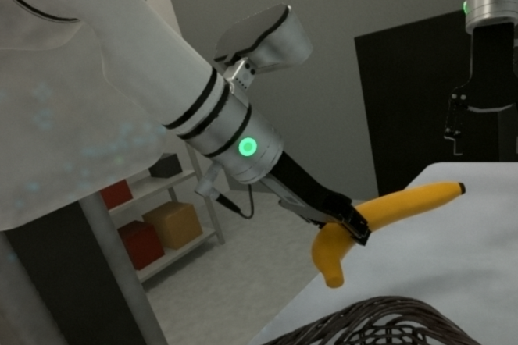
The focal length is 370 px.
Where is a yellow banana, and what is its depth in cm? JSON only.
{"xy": [399, 209], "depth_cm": 40.4}
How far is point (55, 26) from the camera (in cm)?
21.6
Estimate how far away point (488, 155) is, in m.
1.44
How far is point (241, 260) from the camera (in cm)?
219.1
